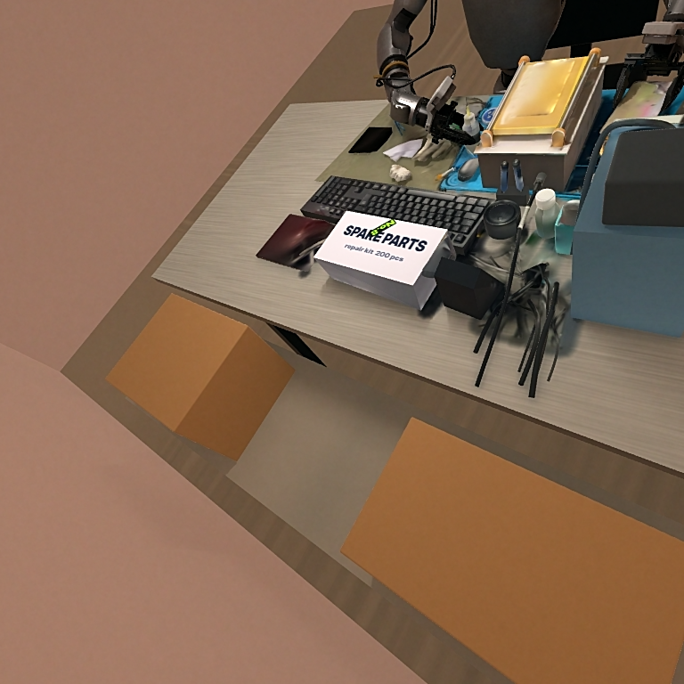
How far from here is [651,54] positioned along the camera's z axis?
2.455 ft

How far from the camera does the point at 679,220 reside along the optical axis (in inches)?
18.31

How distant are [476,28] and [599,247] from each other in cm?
71.1

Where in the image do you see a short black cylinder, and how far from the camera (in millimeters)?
(508, 218), 778 millimeters

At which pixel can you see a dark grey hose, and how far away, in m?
[596,152], 0.576 m

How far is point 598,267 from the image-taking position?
56.3 cm

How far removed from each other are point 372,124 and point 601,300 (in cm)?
82.3

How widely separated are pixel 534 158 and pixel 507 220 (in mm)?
121

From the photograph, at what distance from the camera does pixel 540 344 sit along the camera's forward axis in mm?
646

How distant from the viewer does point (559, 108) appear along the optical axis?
2.477ft

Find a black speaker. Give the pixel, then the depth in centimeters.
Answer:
(455, 280), 68.9 centimeters

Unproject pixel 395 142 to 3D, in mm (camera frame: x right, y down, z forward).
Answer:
(138, -511, 1088)

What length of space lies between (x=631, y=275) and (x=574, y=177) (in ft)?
1.171

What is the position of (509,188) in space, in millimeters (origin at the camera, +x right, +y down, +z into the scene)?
(327, -299, 830)

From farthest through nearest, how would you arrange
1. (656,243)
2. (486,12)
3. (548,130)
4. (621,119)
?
(486,12), (548,130), (621,119), (656,243)

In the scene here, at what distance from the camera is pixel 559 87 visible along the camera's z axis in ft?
2.562

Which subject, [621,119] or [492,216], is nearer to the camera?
[621,119]

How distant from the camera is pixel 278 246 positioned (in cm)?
105.0

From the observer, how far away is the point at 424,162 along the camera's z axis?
100.5cm

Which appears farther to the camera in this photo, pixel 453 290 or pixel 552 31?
pixel 552 31
